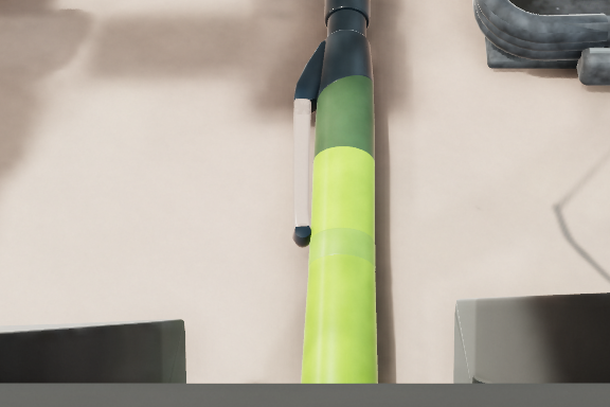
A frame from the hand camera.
How far left/right must the TCP travel to sit in line with the green mechanical pencil? (in m) -> 0.005 m right.
left or right to line up w/ pixel (81, 297)? -> Left.
Please report the distance between the fingertips and pixel (230, 23). (in m) -> 0.087 m.
need to line up on pixel (564, 162), how much each way
(in m) -> 0.046 m right and 0.020 m up.
How far up or down in the gripper frame must the TCP shift to be aligned with the green mechanical pencil? (in m) -> 0.027 m up.
In gripper-forward terms, how far away is the green mechanical pencil from the tips? (in m) -> 0.034 m.
